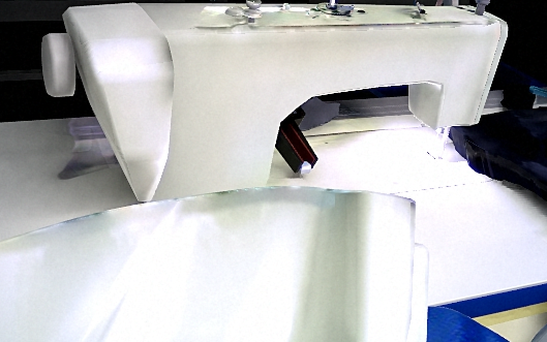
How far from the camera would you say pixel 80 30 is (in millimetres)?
776

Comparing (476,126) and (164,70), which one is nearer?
(164,70)

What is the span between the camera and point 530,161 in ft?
3.531

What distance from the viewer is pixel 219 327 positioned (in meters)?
0.444

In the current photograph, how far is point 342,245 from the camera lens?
1.563 feet

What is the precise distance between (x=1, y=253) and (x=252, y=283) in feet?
0.514

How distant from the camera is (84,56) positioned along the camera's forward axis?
74.8 centimetres

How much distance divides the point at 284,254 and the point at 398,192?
0.577 meters

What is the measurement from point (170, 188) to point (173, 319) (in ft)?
1.559

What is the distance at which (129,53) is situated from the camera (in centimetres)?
75.2

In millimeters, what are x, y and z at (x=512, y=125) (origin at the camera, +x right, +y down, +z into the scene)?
(393, -75, 1190)

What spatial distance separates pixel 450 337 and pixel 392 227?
258mm

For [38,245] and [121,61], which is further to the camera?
[121,61]

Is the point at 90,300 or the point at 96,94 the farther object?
the point at 96,94

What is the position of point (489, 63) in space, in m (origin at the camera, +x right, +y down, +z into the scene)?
(0.309, -0.154, 1.032)

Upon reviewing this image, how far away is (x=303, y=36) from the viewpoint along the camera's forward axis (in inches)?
34.61

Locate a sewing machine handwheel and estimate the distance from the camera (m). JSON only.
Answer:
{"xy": [54, 59], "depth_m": 0.781}

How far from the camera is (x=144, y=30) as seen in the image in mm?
787
